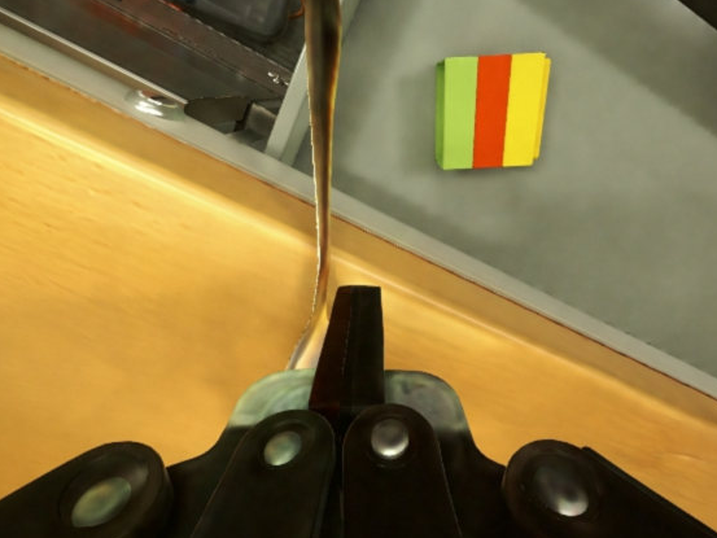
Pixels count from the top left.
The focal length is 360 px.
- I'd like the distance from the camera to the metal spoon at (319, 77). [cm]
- About 11.0 cm.
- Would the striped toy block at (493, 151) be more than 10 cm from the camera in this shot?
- Yep.
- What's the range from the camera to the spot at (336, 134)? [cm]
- About 24.8 cm.
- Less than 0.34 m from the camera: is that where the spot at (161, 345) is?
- Yep.
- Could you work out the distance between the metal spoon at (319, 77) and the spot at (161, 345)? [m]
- About 0.111 m.
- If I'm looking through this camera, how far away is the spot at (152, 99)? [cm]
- About 14.8 cm.
